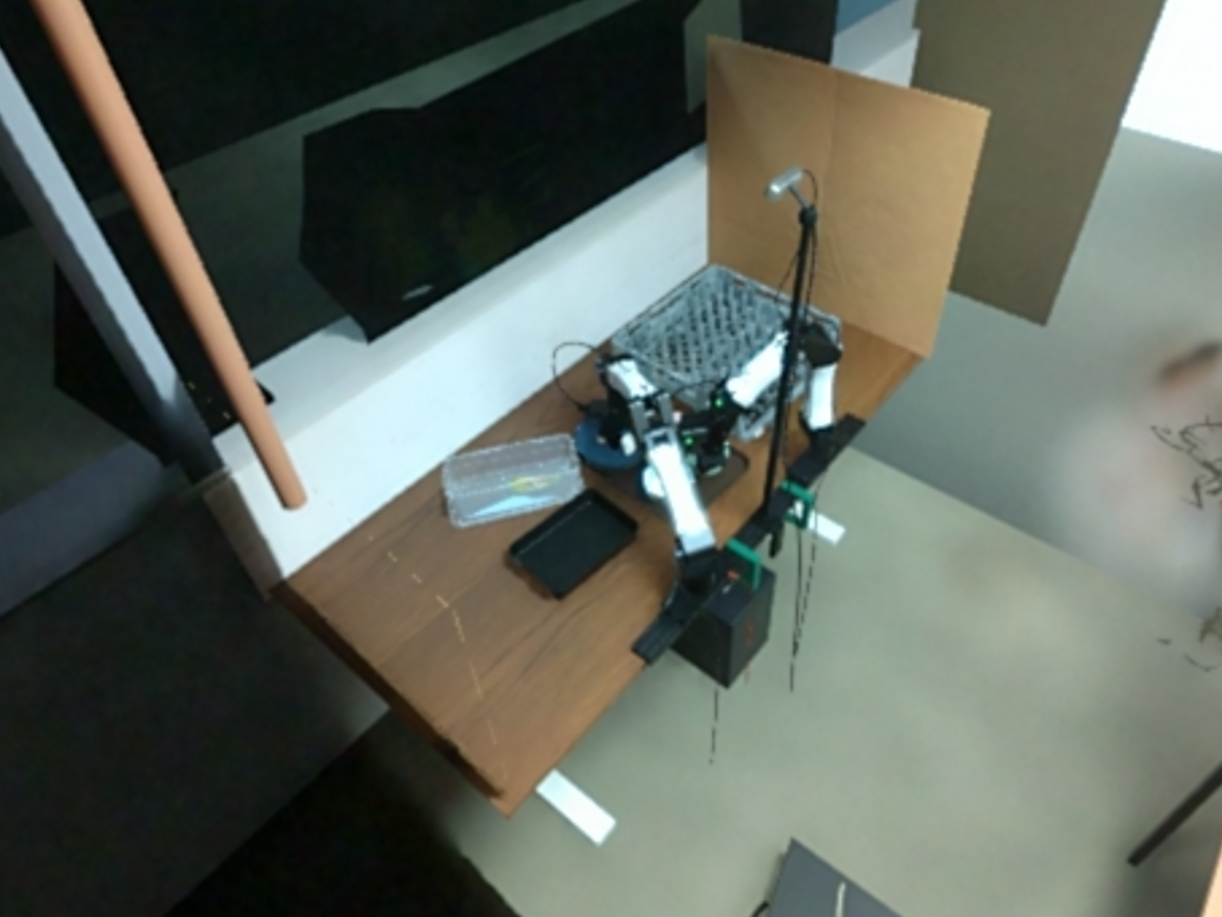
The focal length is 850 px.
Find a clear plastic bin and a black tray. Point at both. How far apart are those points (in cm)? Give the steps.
Clear plastic bin: pixel (470, 481), depth ≈ 213.0 cm
Black tray: pixel (592, 529), depth ≈ 203.0 cm
Gap in the image plane ≈ 33.2 cm
Depth gap = 213.0 − 203.0 = 10.0 cm
Distance = √(gap in the image plane² + depth gap²) = √(33.2² + 10.0²) = 34.7 cm
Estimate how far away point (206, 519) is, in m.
1.711
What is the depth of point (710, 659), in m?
2.488
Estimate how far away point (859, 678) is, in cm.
256.0
